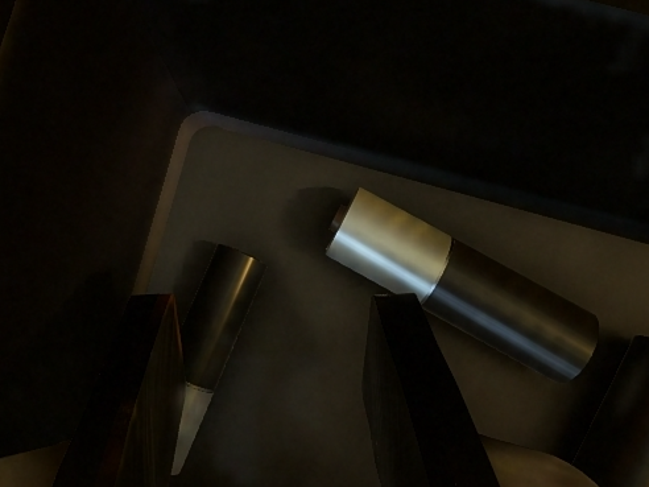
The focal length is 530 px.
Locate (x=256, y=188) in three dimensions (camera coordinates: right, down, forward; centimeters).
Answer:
(-1.5, -1.2, 10.8)

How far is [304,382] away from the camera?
0.349ft

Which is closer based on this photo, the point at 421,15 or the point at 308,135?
the point at 421,15

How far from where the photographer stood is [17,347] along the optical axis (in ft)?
0.24

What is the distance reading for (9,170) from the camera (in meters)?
0.07

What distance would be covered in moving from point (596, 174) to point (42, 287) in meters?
0.10

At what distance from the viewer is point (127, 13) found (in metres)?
0.08

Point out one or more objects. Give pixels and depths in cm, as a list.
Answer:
- battery (507, 321): 9.7 cm

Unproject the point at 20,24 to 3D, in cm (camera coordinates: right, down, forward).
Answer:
(-3.8, -2.7, 6.1)

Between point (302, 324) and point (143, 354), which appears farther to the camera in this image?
point (302, 324)

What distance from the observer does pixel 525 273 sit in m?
0.11

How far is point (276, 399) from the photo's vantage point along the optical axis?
106 mm

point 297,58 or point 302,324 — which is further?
point 302,324

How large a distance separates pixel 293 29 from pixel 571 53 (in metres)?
0.04

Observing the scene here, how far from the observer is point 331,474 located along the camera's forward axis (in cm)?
10.6

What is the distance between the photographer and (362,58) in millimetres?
83

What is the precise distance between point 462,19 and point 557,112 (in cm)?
2.5

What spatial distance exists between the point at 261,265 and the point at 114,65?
0.142 ft
